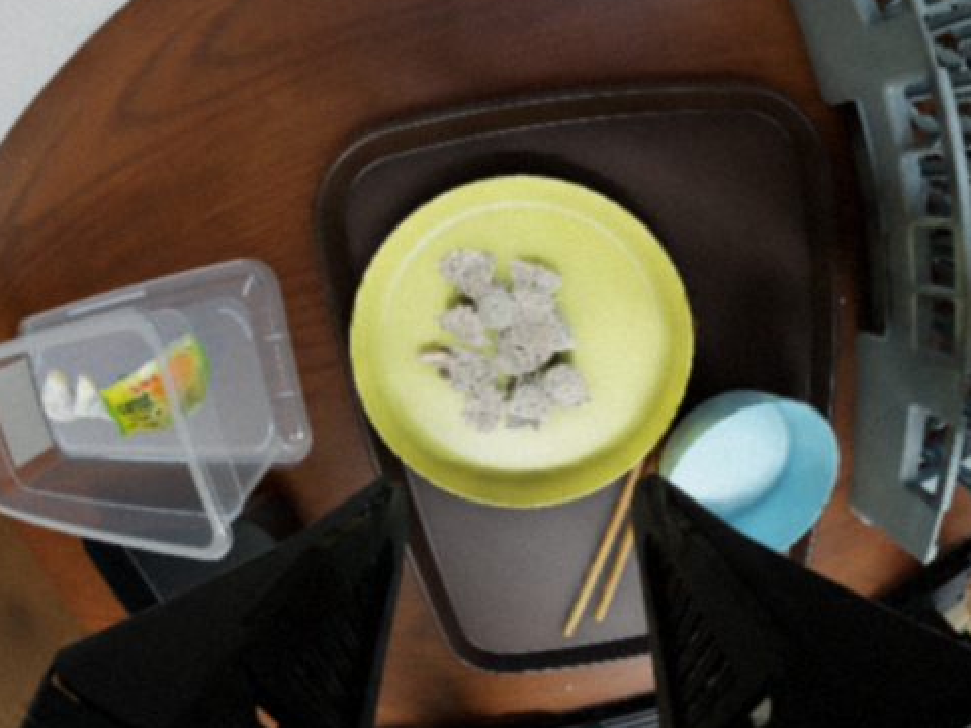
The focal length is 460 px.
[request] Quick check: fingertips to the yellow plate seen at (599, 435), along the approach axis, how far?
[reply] 15.1 centimetres.
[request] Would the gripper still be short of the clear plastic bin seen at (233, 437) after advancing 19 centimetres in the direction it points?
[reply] No.
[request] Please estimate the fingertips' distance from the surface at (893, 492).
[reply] 30.1 centimetres.
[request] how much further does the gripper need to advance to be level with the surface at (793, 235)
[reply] 17.8 centimetres.
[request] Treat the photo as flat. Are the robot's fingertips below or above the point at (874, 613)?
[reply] Above.
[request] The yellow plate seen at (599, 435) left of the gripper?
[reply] No.
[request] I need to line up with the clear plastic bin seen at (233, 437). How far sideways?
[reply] 15.9 centimetres left.
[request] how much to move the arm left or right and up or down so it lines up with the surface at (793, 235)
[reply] 16.4 centimetres right, 2.7 centimetres up.
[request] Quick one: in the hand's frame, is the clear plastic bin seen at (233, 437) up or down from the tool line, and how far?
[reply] 6.5 centimetres down.
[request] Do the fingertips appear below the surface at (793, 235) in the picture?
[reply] Yes.
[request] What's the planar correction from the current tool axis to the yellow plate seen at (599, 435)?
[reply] 4.5 centimetres right, 9.5 centimetres down.
